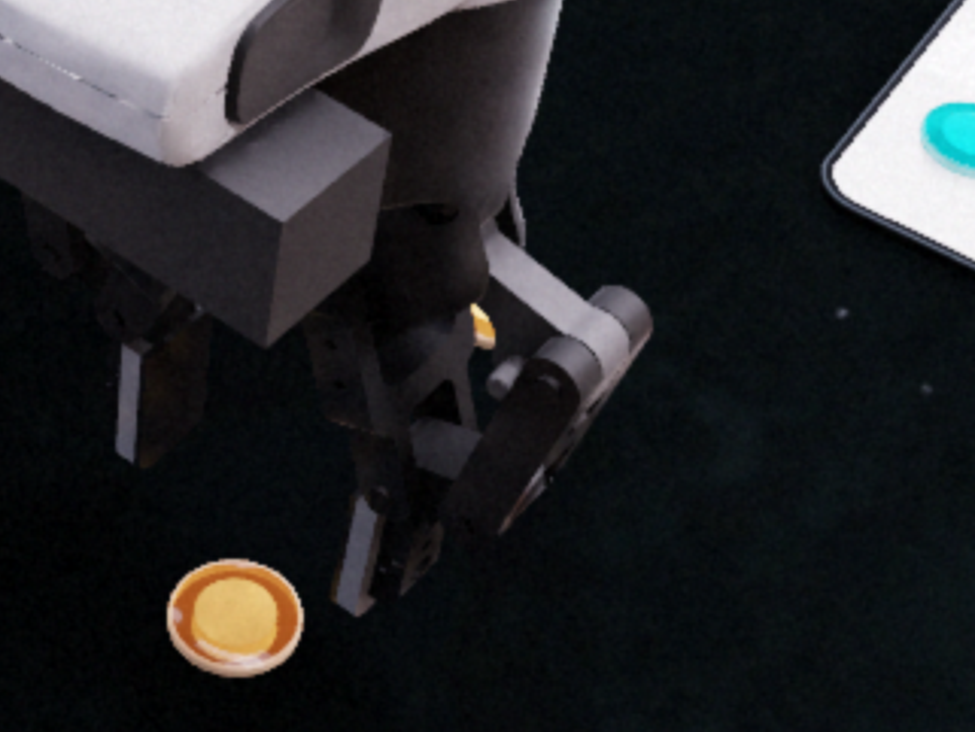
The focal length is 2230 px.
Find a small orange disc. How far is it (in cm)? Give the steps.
Position in the image: (217, 630)
Opposite edges: (167, 619), (302, 619)
Span in the image = 302 − 167 = 135 px
Actual span ≈ 3.0 cm
Distance = focal length × actual span ÷ span in the image = 2230 × 3.0 ÷ 135 = 49.6 cm
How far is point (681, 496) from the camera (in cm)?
53.4
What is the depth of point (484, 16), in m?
0.347
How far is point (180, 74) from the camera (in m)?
0.287
